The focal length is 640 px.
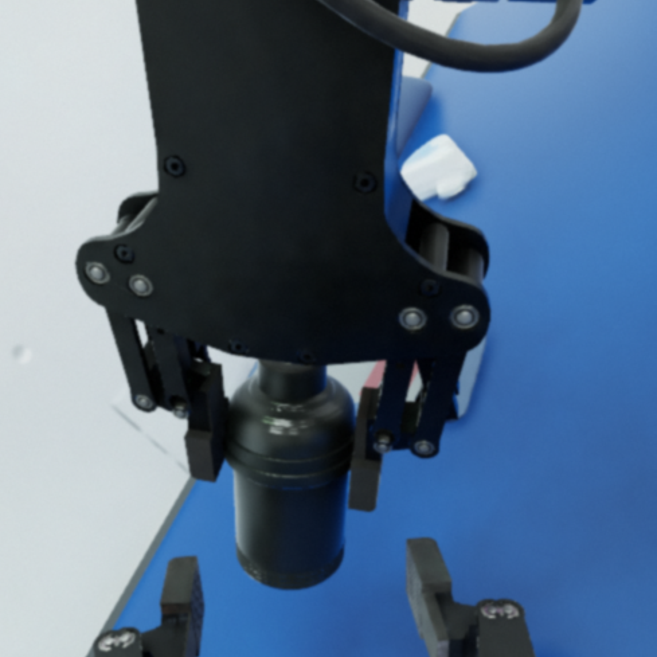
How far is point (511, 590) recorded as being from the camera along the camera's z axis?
226 millimetres

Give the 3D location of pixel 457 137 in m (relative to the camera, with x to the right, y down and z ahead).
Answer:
(0.099, -0.148, 0.524)

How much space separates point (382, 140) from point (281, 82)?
0.02 metres

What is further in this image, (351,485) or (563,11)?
(351,485)

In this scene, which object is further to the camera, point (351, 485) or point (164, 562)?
point (164, 562)

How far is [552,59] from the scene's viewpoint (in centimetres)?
52.3

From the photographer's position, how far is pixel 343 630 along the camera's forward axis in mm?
251

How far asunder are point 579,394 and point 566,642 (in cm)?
10.4

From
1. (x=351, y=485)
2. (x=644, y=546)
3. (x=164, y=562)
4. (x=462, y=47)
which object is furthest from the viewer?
(x=164, y=562)

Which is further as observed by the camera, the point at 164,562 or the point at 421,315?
the point at 164,562

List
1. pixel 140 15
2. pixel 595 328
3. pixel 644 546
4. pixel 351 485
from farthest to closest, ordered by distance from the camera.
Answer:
pixel 595 328 → pixel 644 546 → pixel 351 485 → pixel 140 15

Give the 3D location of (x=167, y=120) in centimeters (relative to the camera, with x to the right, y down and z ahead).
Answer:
(-3.0, -3.8, 11.7)

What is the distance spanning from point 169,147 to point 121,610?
0.987 ft

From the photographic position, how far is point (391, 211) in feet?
0.42

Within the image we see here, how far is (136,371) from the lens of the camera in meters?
0.16

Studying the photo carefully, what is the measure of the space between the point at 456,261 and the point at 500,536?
0.463ft

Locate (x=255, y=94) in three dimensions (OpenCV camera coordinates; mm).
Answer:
(-13, -40, 112)

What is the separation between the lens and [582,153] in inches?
15.88

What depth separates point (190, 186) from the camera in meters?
0.12

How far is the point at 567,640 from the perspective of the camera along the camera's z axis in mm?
203

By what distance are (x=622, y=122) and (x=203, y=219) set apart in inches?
13.85

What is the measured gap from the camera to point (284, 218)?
4.93 inches
